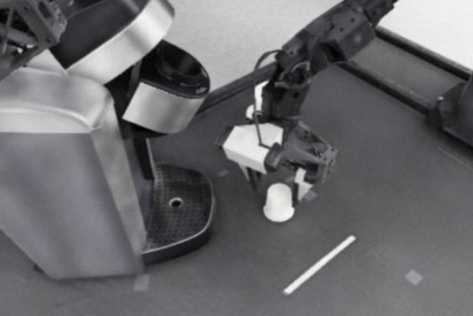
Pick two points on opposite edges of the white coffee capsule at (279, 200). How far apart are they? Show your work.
Real size ≈ 6.0 cm
Edge pixels: (279, 183), (279, 221)
Apparent size = 221 - 183 = 38 px
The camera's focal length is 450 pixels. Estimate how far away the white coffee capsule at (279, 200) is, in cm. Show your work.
Distance = focal length * real size / apparent size = 450 * 6.0 / 38 = 71.1 cm
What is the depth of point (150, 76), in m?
0.496
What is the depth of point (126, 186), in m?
0.555
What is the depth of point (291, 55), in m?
0.561
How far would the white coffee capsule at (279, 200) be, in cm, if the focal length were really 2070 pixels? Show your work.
Distance = focal length * real size / apparent size = 2070 * 6.0 / 38 = 326.8 cm
